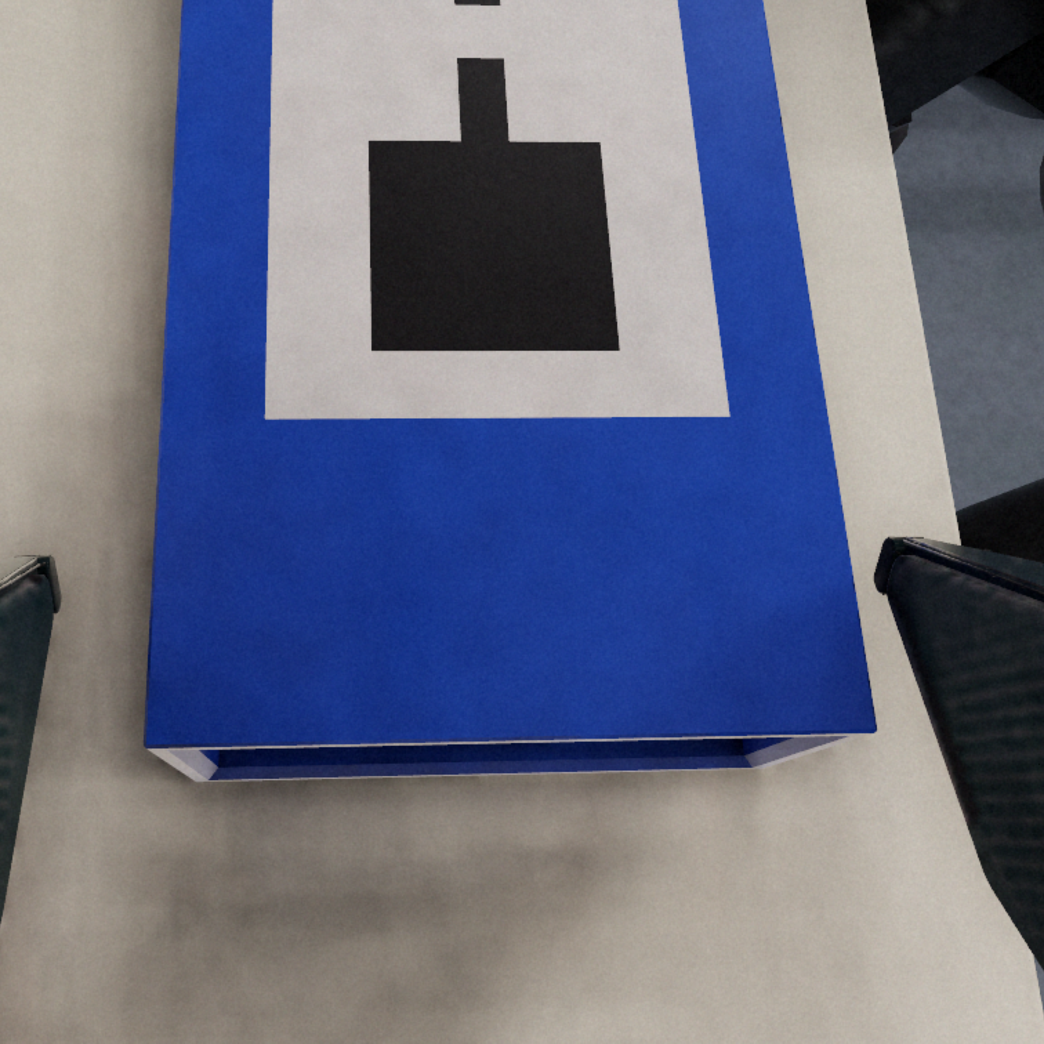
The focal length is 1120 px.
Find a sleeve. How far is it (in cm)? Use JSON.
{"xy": [417, 428], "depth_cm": 10.4}
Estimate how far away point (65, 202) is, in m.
0.146
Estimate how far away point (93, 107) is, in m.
0.151
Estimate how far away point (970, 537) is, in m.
0.285
